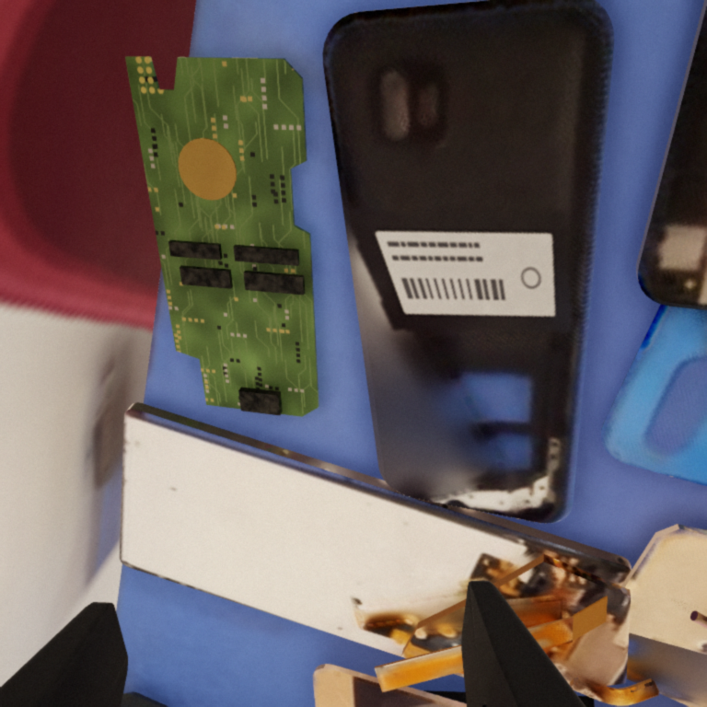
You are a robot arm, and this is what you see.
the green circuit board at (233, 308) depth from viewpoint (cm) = 18.0
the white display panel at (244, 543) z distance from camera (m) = 0.223
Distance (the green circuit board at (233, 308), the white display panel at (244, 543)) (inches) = 3.4
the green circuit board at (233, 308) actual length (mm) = 95
